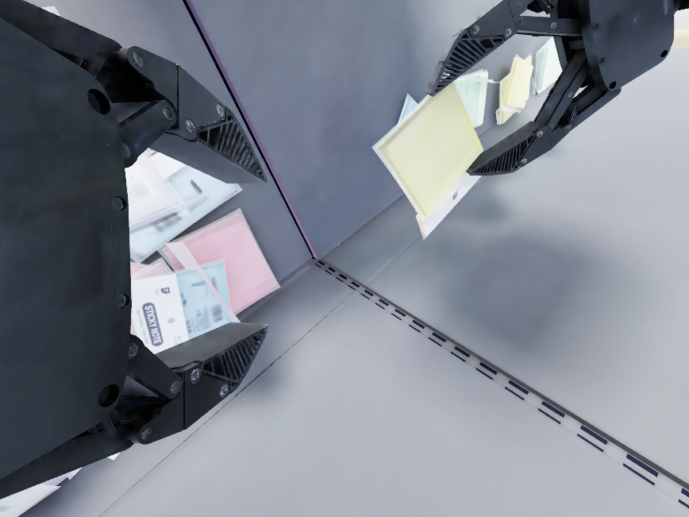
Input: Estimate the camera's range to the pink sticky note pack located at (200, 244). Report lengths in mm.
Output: roughly 285 millimeters
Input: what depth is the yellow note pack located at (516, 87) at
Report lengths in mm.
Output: roughly 501 millimeters
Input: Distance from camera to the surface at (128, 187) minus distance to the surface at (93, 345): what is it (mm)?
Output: roughly 163 millimeters
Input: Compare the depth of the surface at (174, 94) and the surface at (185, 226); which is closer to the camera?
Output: the surface at (174, 94)
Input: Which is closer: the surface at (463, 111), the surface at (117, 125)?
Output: the surface at (117, 125)
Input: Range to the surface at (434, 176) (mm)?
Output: roughly 257 millimeters
